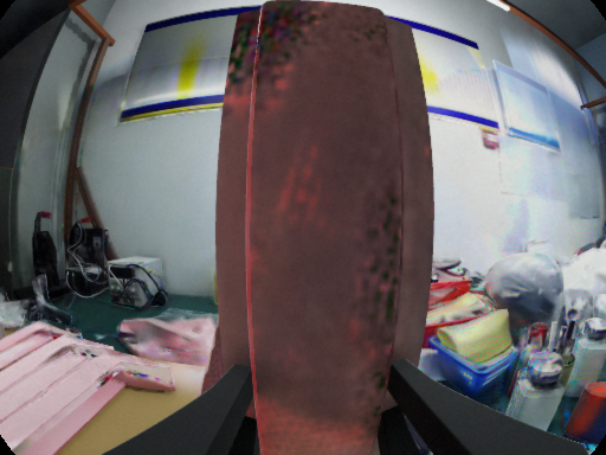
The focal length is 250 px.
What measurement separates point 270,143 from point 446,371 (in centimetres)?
51.3

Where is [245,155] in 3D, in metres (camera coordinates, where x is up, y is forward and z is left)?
(0.018, 0.060, 0.014)

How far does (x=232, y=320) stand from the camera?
62 mm

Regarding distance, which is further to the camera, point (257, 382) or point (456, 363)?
point (456, 363)

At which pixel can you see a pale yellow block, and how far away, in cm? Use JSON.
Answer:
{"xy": [468, 339], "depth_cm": 37.6}

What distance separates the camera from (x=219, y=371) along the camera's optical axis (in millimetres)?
178

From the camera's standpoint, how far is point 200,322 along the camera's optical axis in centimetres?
50.9

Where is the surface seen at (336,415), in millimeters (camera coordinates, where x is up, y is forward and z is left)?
(-54, 59, -10)

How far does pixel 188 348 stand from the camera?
42.3 centimetres

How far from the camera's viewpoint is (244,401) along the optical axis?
5.1 cm

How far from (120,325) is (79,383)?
0.420 m

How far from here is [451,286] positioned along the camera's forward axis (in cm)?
71.4

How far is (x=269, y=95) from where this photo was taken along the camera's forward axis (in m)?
0.056

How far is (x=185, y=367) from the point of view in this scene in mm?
307

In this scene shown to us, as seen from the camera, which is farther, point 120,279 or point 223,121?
point 120,279

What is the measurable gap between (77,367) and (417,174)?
0.383 meters

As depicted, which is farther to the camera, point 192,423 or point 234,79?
point 234,79
